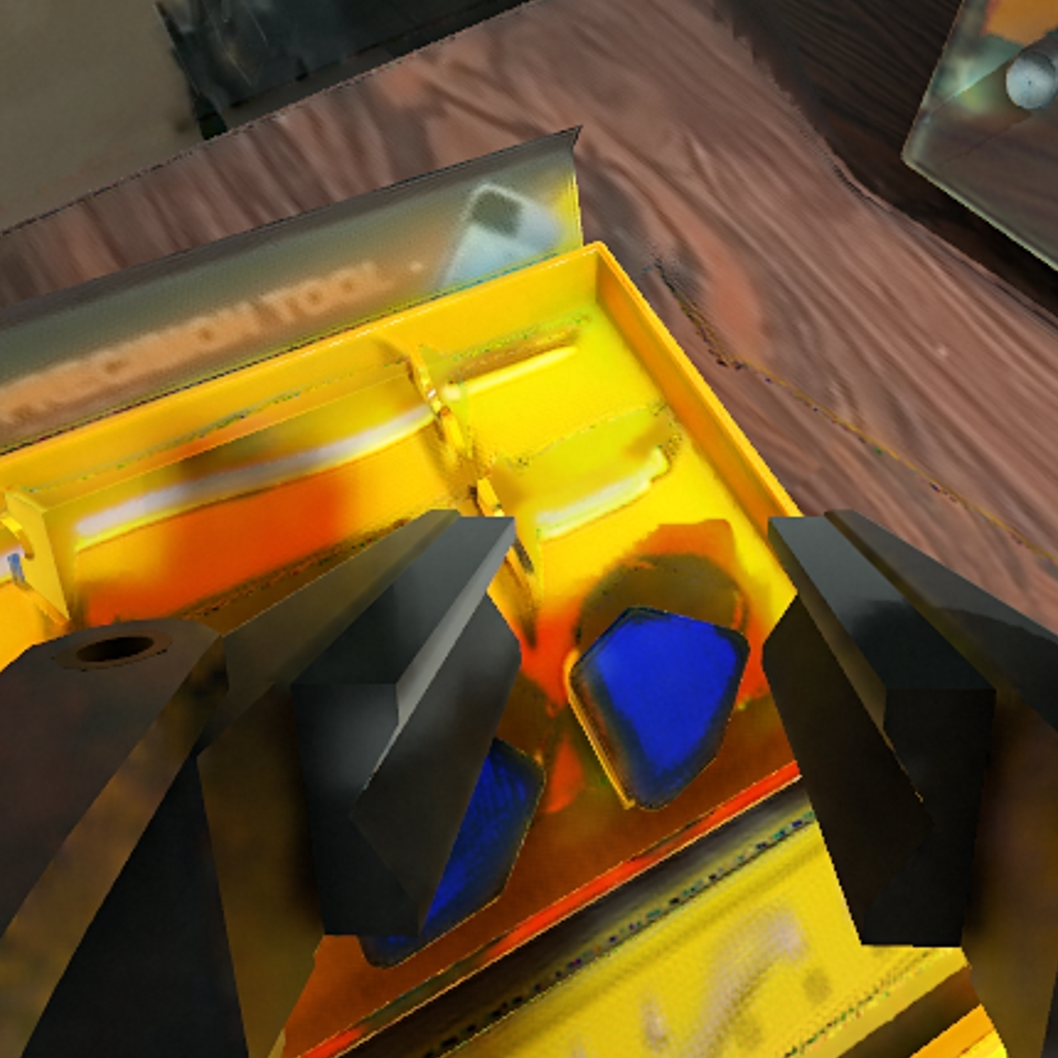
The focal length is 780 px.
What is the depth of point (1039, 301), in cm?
17.8
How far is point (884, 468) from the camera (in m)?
0.16
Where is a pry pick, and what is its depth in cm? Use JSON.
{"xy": [648, 707], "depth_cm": 11.6}
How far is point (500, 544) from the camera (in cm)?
9.5
